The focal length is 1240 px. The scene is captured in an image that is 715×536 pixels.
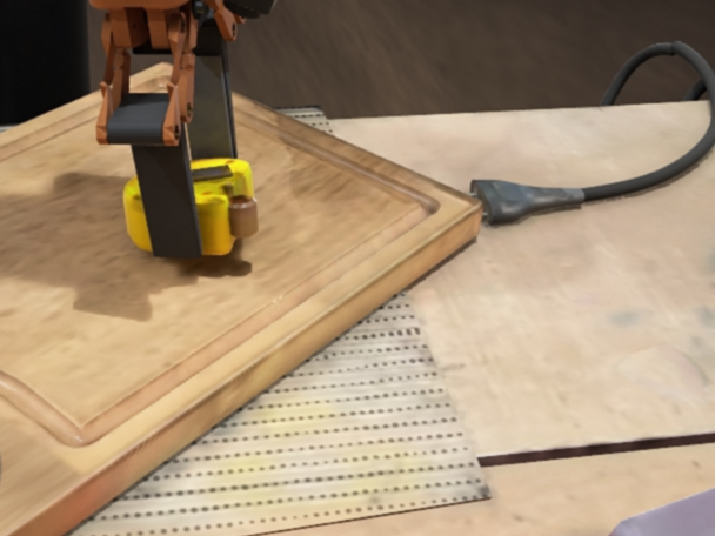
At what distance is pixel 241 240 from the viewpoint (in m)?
0.574

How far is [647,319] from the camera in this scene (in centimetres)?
58.9

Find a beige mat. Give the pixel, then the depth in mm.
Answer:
[303,439], 498 mm

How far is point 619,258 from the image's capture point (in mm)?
630

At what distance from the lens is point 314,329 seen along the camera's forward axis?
531 millimetres

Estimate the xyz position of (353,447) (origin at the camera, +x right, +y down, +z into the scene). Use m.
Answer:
(-0.002, 0.072, 0.497)

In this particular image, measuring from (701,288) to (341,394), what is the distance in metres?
0.200

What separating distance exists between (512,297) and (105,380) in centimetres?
20.6

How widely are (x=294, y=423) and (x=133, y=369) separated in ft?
0.226

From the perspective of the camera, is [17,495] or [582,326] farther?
[582,326]

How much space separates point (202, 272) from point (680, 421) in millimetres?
214

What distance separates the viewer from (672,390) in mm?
547

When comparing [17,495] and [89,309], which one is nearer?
[17,495]

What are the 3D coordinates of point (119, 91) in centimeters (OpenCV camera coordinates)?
(-9.5, -7.1, 49.3)

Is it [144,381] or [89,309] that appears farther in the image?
[89,309]

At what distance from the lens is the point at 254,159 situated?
63.5 cm

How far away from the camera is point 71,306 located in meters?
0.522

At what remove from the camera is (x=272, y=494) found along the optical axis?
18.55 inches
